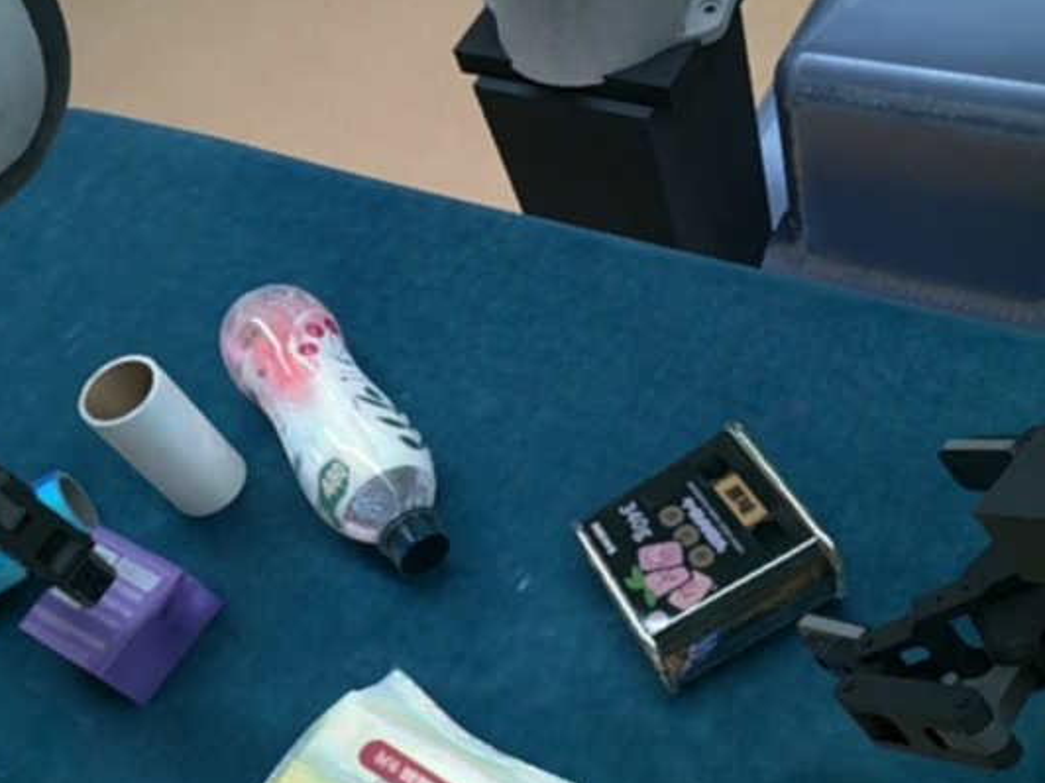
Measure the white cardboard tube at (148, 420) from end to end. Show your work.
Physical span ~ 10.4 cm
Edge pixels: (99, 371), (229, 501)
Span in the image = sqrt((229 - 99)**2 + (501 - 371)**2) = 184 px
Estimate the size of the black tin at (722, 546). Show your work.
Physical span ~ 9.5 cm
Edge pixels: (620, 610), (799, 500)
Span in the image = sqrt((799 - 620)**2 + (610 - 500)**2) = 210 px
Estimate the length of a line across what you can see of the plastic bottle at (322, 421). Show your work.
Physical span ~ 5.8 cm
Edge pixels: (285, 447), (375, 386)
Span in the image = sqrt((375 - 285)**2 + (447 - 386)**2) = 109 px
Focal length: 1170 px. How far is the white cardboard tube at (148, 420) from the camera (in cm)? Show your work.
Distance from the camera = focal length * physical span / span in the image = 1170 * 10.4 / 184 = 66.1 cm
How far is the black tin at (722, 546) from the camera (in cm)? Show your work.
Distance from the camera = focal length * physical span / span in the image = 1170 * 9.5 / 210 = 52.9 cm
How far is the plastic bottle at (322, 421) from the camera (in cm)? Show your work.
Distance from the camera = focal length * physical span / span in the image = 1170 * 5.8 / 109 = 62.3 cm
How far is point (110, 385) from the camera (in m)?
0.636
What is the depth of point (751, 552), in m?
0.527
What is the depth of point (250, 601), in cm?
64.5
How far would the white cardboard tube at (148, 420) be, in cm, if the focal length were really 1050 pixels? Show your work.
Distance from the camera = focal length * physical span / span in the image = 1050 * 10.4 / 184 = 59.3 cm
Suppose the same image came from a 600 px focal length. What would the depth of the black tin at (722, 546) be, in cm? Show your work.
Distance from the camera = focal length * physical span / span in the image = 600 * 9.5 / 210 = 27.1 cm
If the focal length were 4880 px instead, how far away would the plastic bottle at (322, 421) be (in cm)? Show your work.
Distance from the camera = focal length * physical span / span in the image = 4880 * 5.8 / 109 = 259.7 cm
